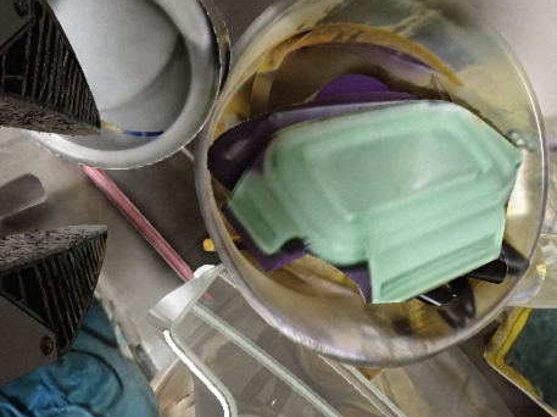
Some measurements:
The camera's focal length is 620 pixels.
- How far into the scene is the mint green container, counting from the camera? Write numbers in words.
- three hundred seventy-six millimetres
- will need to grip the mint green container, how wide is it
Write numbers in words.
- one hundred five millimetres
